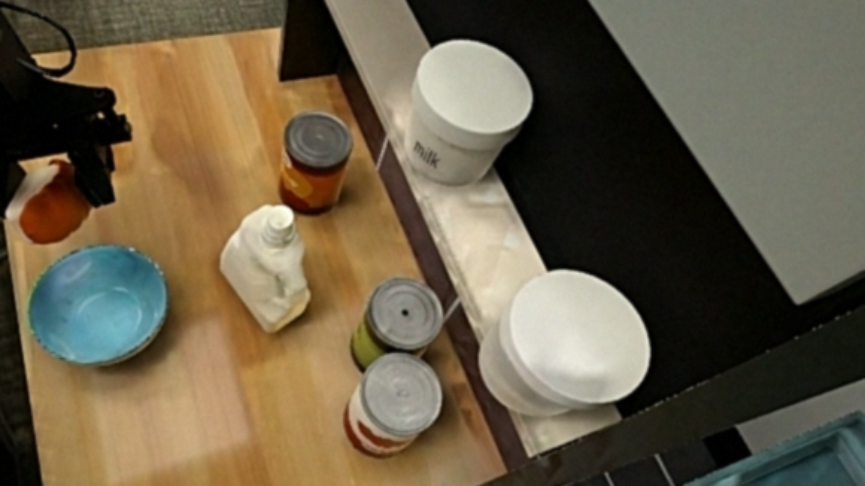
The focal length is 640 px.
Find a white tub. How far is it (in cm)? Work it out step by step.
Location: (558, 352)
Edge pixels: (479, 354), (645, 328)
Size in the image = √((645 - 479)² + (354 - 328)²) = 168 px
Physical size ≈ 6.5 cm
Distance = focal length · physical size / size in the image = 640 · 6.5 / 168 = 24.8 cm
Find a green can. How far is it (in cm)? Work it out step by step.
Location: (412, 327)
Edge pixels: (362, 314), (429, 344)
Size in the image = √((429 - 362)² + (344 - 314)²) = 73 px
Physical size ≈ 4.1 cm
Distance = focal length · physical size / size in the image = 640 · 4.1 / 73 = 35.9 cm
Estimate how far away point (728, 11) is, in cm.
13.6
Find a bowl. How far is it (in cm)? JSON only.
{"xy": [93, 312], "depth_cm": 37.7}
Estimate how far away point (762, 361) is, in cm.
14.9
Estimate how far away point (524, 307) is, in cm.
23.4
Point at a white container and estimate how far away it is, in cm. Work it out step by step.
Location: (470, 103)
Edge pixels: (442, 184), (488, 46)
Size in the image = √((488 - 442)² + (184 - 46)²) = 145 px
Physical size ≈ 6.7 cm
Distance = focal length · physical size / size in the image = 640 · 6.7 / 145 = 29.6 cm
